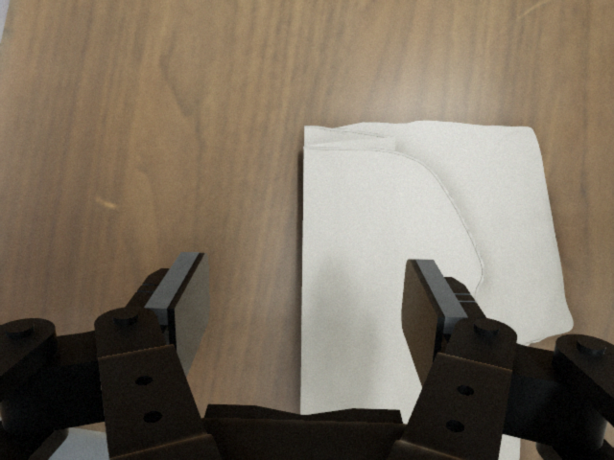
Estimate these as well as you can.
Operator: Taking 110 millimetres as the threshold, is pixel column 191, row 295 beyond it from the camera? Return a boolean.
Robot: true
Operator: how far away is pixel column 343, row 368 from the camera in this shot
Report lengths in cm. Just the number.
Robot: 21.4
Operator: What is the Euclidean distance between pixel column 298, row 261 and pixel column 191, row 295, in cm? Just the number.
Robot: 9.8
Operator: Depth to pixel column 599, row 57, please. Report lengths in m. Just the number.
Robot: 0.244
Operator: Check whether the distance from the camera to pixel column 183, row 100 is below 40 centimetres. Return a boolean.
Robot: true
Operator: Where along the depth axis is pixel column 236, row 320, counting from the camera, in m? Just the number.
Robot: 0.224
